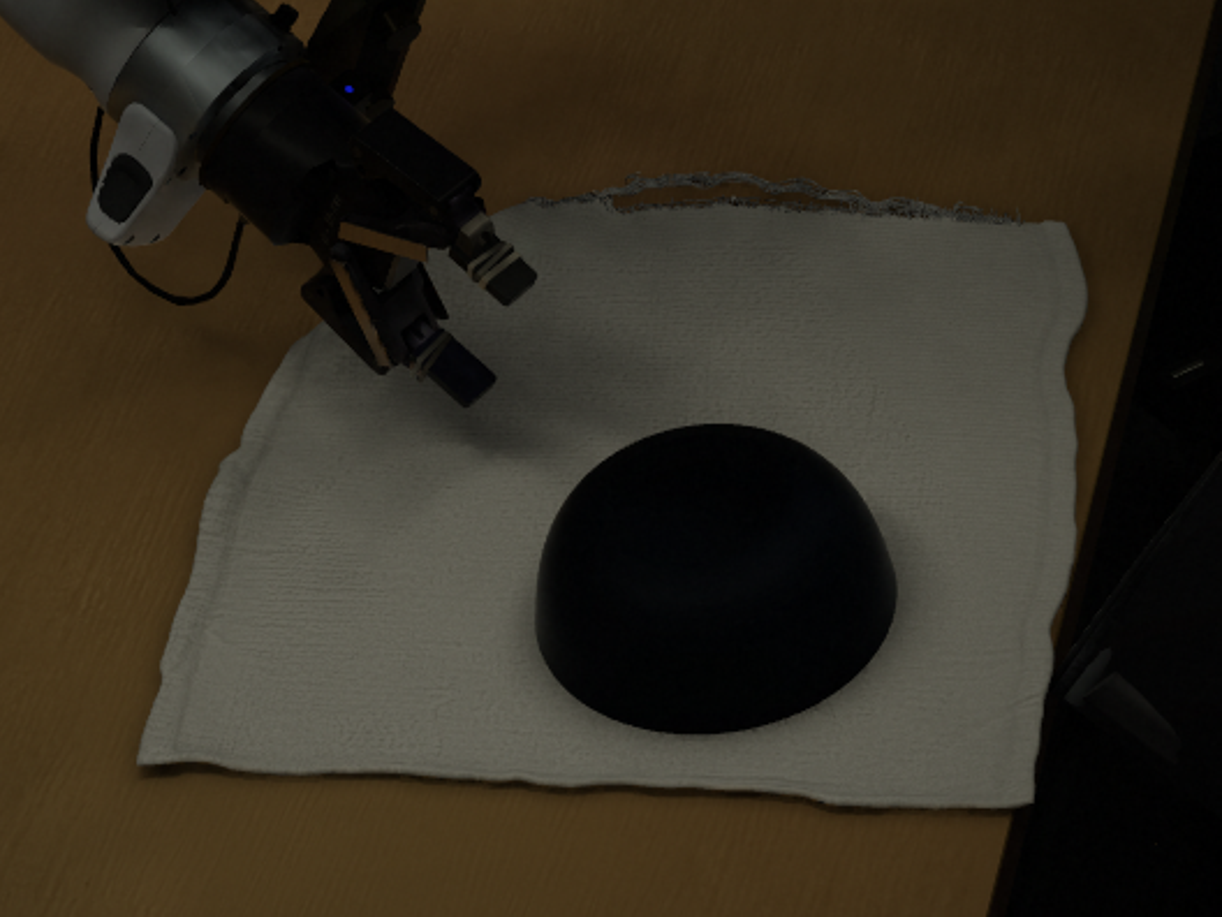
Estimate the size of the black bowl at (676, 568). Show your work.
Actual span ~ 16.6 cm
Edges: (536, 578), (895, 578)
Span in the image = 895 - 536 = 359 px
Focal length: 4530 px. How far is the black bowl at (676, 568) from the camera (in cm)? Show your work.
Depth = focal length * actual span / span in the image = 4530 * 16.6 / 359 = 209.5 cm
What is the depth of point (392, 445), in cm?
225.3
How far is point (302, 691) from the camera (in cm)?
213.4
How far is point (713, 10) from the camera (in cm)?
248.4
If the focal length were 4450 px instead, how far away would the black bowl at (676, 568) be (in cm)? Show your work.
Depth = focal length * actual span / span in the image = 4450 * 16.6 / 359 = 205.8 cm
